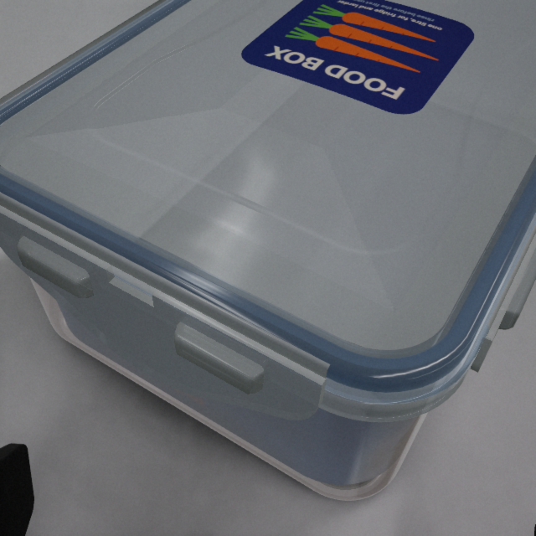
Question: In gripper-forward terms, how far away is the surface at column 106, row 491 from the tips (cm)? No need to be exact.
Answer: 4 cm.

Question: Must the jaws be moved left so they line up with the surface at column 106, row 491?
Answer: Yep.

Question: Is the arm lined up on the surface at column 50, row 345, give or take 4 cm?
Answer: Nope.

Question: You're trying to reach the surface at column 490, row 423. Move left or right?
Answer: Right.

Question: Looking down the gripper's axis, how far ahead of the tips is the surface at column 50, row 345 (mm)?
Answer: 74 mm.

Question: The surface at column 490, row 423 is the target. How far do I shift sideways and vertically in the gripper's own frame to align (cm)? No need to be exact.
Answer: Right: 6 cm / down: 3 cm.

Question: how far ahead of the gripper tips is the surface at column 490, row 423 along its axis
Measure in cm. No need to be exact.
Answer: 6 cm.

